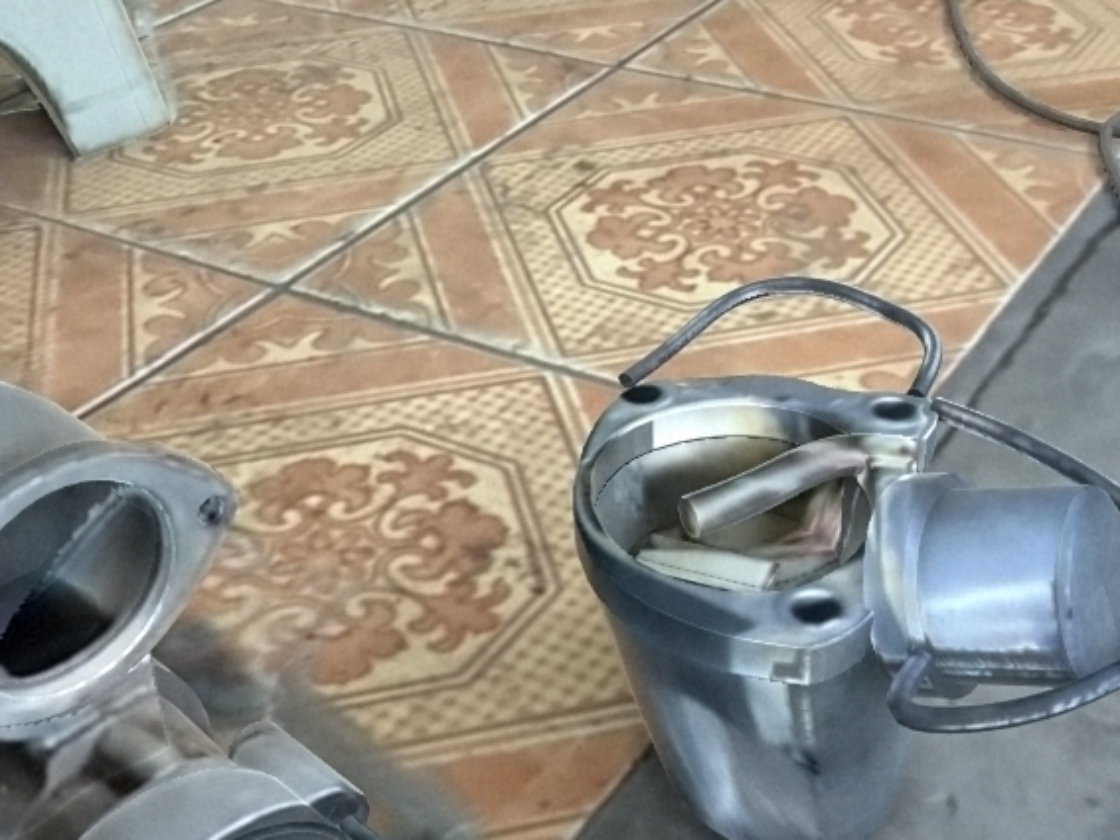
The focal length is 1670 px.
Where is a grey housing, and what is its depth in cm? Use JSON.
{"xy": [775, 692], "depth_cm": 41.7}
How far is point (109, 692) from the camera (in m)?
0.363
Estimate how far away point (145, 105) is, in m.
0.925
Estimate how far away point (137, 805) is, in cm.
35.9
